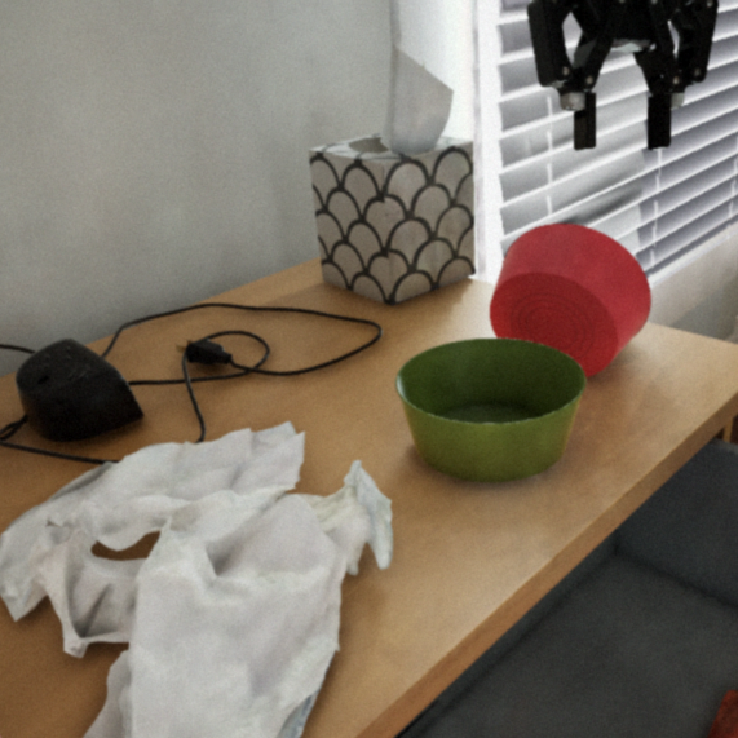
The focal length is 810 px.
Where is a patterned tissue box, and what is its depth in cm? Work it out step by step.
Position in the image: (362, 190)
Opposite edges: (311, 182), (474, 164)
Apparent span = sqrt((474 - 311)**2 + (182 - 164)**2) = 164 px
Physical span ~ 15.5 cm
Distance from the camera = focal length * physical span / apparent span = 810 * 15.5 / 164 = 76.6 cm
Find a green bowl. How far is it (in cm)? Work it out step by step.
Position in the image: (474, 432)
Opposite edges: (403, 409), (577, 409)
Apparent span = 577 - 403 = 174 px
Physical span ~ 10.4 cm
Distance from the camera = focal length * physical span / apparent span = 810 * 10.4 / 174 = 48.4 cm
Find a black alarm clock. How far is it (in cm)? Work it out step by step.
Position in the image: (88, 389)
Opposite edges: (23, 410), (119, 372)
Apparent span = sqrt((119 - 23)**2 + (410 - 372)**2) = 103 px
Physical span ~ 7.7 cm
Distance from the camera = focal length * physical span / apparent span = 810 * 7.7 / 103 = 60.6 cm
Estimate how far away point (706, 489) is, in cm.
67.3
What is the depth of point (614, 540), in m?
0.766
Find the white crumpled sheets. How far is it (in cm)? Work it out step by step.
Position in the image: (235, 604)
Opposite edges: (109, 670), (365, 472)
Apparent span = sqrt((365 - 109)**2 + (670 - 472)**2) = 324 px
Physical span ~ 16.0 cm
Distance from the camera = focal length * physical span / apparent span = 810 * 16.0 / 324 = 40.0 cm
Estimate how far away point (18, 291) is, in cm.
71.1
